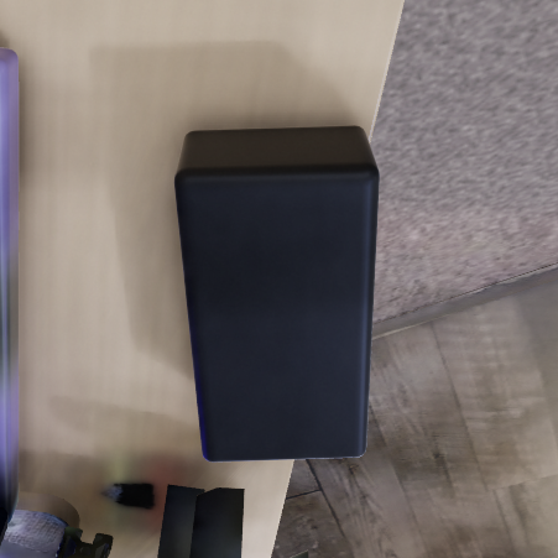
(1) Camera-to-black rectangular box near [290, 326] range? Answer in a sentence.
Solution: The distance from the camera to the black rectangular box near [290, 326] comes out to 29.6 centimeters.
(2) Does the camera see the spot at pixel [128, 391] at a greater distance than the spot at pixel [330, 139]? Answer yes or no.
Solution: yes
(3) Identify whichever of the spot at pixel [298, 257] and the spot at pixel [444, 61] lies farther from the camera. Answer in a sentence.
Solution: Out of the spot at pixel [298, 257] and the spot at pixel [444, 61], the one further from the camera is the spot at pixel [444, 61].
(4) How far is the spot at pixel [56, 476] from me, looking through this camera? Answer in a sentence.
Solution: The distance between the lens and the spot at pixel [56, 476] is 40.9 centimeters.
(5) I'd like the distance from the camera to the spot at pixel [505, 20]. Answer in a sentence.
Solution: Measured from the camera, the spot at pixel [505, 20] is 99.4 centimeters away.
